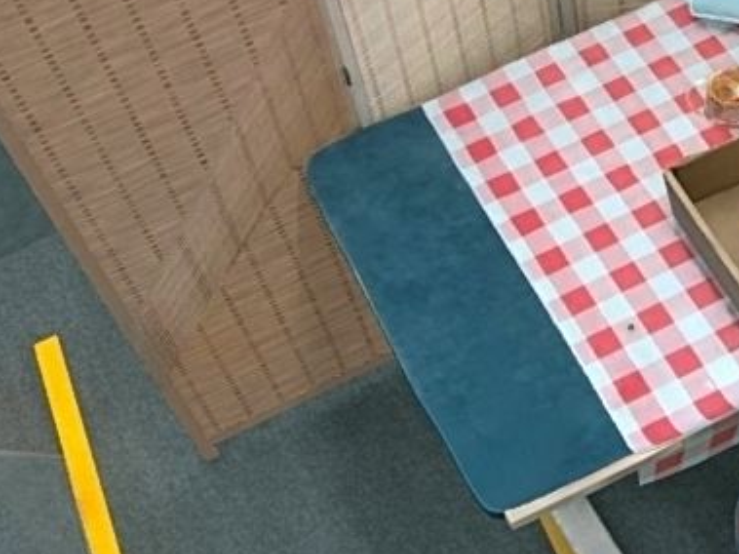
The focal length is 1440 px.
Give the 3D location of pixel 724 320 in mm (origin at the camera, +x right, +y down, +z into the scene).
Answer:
(497, 62, 2000)

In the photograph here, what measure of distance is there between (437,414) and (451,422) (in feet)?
0.077

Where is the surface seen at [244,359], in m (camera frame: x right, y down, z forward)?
(-0.231, 0.153, 2.688)

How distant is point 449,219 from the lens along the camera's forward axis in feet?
7.185

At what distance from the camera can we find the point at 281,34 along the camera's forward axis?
2105 millimetres

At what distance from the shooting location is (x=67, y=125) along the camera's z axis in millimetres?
2082

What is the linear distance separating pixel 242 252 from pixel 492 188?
0.481m

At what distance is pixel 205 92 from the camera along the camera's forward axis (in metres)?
2.133

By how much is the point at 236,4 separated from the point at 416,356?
560mm

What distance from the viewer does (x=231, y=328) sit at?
2599 mm

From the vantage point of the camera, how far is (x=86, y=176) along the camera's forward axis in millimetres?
2174

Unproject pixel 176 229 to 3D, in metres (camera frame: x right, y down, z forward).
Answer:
(-0.312, -0.078, 2.339)

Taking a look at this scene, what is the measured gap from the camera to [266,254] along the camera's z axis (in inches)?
97.59

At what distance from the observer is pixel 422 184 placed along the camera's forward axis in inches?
88.09

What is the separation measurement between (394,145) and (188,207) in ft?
1.132

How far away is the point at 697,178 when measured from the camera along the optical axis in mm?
2072

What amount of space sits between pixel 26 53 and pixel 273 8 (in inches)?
13.91
